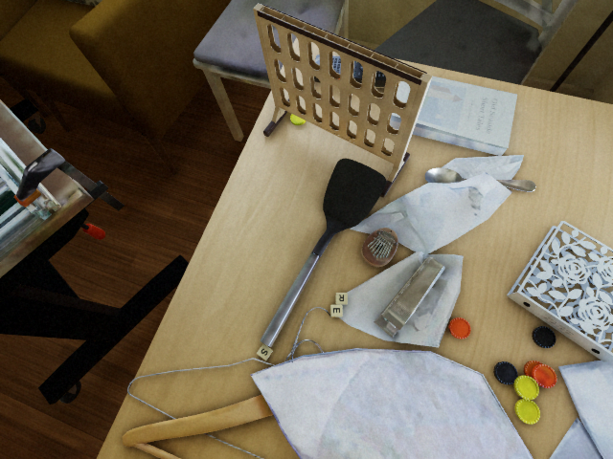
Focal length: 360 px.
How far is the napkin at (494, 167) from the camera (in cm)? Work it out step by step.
Real size ~ 11.7 cm
Opposite edges: (453, 170), (519, 166)
Apparent size = sqrt((519 - 453)**2 + (170 - 166)**2) = 66 px
Distance from the camera = focal length * real size / apparent size = 360 * 11.7 / 66 = 63.8 cm
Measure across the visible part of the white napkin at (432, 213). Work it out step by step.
Real size ~ 11.2 cm
Opposite edges: (419, 187), (447, 243)
Apparent size = sqrt((447 - 419)**2 + (243 - 187)**2) = 63 px
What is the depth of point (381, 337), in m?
0.559
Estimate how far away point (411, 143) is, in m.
0.679
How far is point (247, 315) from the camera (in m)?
0.587
